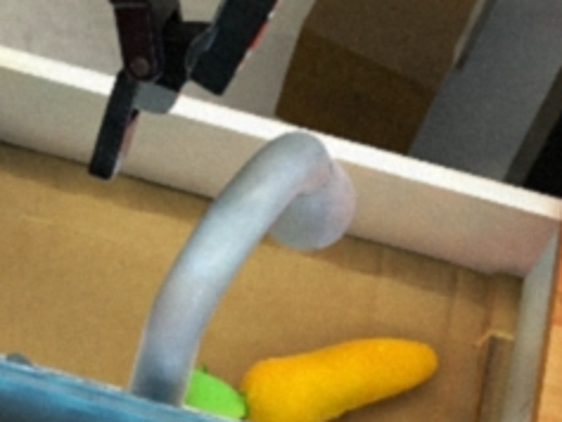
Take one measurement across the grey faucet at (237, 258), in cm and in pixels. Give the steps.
Actual span: about 10.1 cm
Endpoints: (133, 371), (331, 158)
Span in pixels = sqrt((331 - 133)^2 + (371 - 158)^2) = 291 px
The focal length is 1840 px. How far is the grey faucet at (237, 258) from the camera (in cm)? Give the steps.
Depth = focal length * actual span / span in pixels = 1840 * 10.1 / 291 = 63.9 cm
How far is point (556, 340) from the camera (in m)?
0.830
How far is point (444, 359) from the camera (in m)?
0.916
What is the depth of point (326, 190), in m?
0.662
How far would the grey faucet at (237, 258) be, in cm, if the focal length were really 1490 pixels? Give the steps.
Depth = focal length * actual span / span in pixels = 1490 * 10.1 / 291 = 51.7 cm
